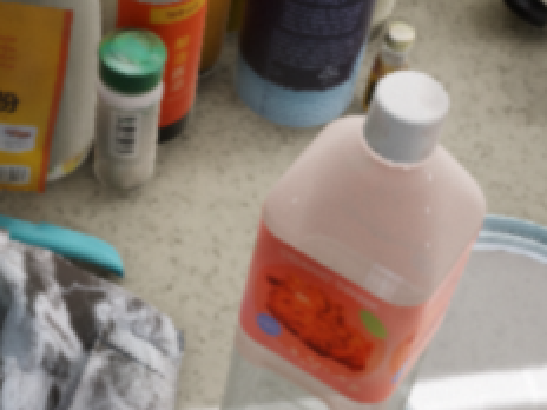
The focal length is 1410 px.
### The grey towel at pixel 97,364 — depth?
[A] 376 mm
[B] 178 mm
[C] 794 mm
C

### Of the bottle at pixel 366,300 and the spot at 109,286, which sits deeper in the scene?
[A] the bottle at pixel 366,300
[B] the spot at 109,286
B

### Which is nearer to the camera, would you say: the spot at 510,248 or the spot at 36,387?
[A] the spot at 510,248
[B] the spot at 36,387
B

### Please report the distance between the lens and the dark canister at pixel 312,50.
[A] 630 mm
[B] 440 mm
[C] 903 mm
C

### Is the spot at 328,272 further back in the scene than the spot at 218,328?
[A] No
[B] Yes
A

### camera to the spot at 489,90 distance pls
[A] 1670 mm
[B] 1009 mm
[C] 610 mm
B

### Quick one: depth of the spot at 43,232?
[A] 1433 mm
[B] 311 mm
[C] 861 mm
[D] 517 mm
C

